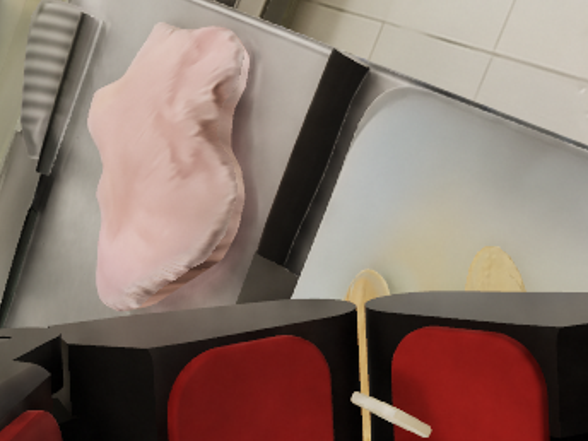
Input: Do you think the pink cloth at (200,76) or the knife at (72,70) is closer to the camera? Reply in plain English.
Output: That's the pink cloth.
Input: dist the spot at (255,12) to the pink cloth at (200,76)? Answer in meters. Reply in plain English.
Output: About 1.150m.
Input: Compute the norm of the vector from the knife at (72,70) to the spot at (431,182). Answer in meters. Reply in plain English.
Output: Best guess: 0.409m.
Input: What's the camera's distance to the spot at (255,12)? Answer in meters. Reply in plain English.
Output: About 1.591m from the camera.
Input: Estimate the camera's range to the spot at (204,185). Answer in meters. Reply in plain English.
Output: Its depth is about 0.464m.
Input: Which is the far one, the spot at (540,323) or the spot at (431,182)? Reply in plain English.
Output: The spot at (431,182) is the more distant one.
